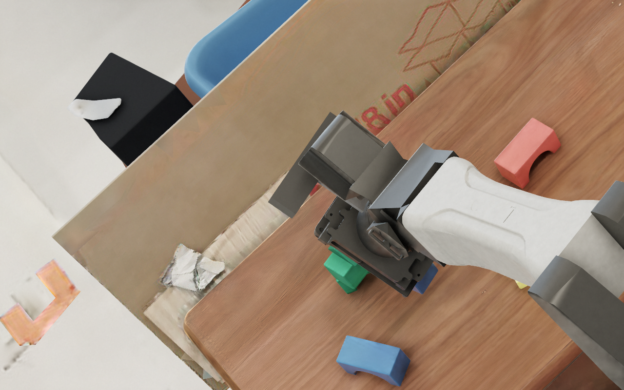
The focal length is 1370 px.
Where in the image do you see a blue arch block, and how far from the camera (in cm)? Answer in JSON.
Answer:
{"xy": [354, 347], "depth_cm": 131.1}

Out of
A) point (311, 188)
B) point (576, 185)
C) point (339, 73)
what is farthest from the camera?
point (339, 73)

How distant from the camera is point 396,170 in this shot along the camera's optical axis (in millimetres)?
1069

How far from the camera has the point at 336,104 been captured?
1453mm

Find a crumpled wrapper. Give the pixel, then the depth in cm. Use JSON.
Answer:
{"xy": [192, 277], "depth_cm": 145.2}

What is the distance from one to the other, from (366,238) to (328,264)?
0.18 metres

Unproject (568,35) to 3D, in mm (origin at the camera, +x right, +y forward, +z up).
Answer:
(268, 1432, 166)

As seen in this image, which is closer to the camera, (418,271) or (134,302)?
(418,271)

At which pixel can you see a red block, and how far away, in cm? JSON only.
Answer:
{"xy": [522, 146], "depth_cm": 134.9}

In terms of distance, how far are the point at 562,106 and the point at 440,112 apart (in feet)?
0.43

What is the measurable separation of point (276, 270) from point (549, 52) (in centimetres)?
36.5

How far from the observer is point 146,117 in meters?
1.63

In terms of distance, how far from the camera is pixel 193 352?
1500 mm

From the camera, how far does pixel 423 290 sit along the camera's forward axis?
1.28 m

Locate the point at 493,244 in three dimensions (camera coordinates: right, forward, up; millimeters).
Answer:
(118, 895, -33)

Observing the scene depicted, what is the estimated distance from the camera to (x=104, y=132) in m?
1.64

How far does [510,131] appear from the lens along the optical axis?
55.16 inches

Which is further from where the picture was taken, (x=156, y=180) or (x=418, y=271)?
(x=156, y=180)

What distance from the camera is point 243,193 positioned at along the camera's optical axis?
1447 millimetres

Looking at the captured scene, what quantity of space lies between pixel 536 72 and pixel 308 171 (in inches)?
16.35
